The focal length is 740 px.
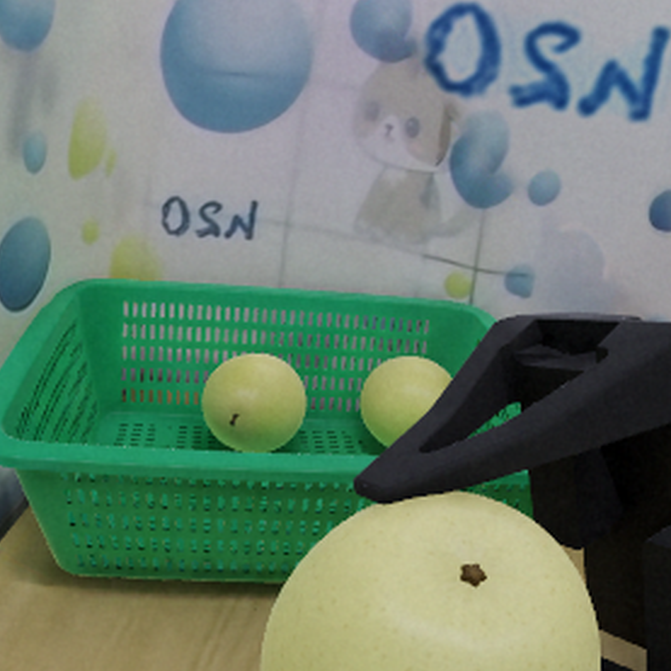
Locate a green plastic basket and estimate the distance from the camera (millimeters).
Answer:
(110, 454), 335 millimeters

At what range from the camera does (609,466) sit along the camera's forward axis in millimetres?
215

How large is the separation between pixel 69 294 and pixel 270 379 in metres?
0.167

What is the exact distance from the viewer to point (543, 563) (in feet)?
0.429

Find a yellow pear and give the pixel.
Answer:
(410,626)

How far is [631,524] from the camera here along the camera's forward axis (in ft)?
0.691

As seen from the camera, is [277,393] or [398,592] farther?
[277,393]

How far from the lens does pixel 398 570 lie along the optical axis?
12.6cm

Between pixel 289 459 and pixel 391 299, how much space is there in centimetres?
26.9

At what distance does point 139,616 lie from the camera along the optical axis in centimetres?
37.8

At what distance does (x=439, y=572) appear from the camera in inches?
4.99

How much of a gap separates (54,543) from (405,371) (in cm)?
27.7

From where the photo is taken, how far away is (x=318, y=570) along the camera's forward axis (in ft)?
0.443

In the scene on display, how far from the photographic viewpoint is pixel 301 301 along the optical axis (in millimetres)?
580

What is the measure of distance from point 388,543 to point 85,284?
0.471m

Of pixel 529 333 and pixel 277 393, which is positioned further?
pixel 277 393

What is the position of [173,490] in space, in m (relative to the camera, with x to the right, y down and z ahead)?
(-0.083, 0.077, 0.360)

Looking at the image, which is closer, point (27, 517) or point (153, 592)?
point (153, 592)

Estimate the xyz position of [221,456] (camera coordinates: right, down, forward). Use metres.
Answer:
(-0.055, 0.057, 0.345)
